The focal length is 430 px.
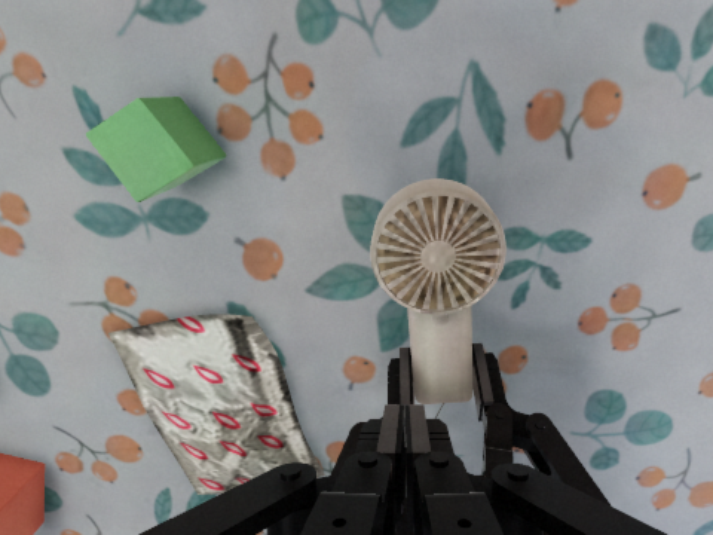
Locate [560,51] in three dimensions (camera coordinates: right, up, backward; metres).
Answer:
(0.104, 0.110, -0.207)

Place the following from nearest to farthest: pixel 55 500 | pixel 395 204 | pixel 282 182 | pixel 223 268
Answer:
pixel 395 204 < pixel 282 182 < pixel 223 268 < pixel 55 500

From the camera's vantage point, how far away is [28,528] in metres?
0.364

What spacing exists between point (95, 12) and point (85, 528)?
0.396 meters

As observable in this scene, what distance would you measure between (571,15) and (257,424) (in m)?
0.314

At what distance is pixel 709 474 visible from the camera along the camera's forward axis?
30.1 cm

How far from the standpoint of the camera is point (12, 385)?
1.078 ft

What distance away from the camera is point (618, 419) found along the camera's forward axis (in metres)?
0.289

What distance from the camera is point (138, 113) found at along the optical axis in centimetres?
20.4

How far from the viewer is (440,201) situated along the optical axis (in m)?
0.186

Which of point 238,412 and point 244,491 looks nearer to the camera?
point 244,491

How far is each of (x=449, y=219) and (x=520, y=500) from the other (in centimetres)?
12.4

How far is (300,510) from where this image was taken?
0.319ft

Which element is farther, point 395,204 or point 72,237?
point 72,237

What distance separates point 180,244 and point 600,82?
25.5cm

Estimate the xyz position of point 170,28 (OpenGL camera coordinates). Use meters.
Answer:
(-0.093, 0.121, -0.225)

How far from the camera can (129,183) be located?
218 millimetres
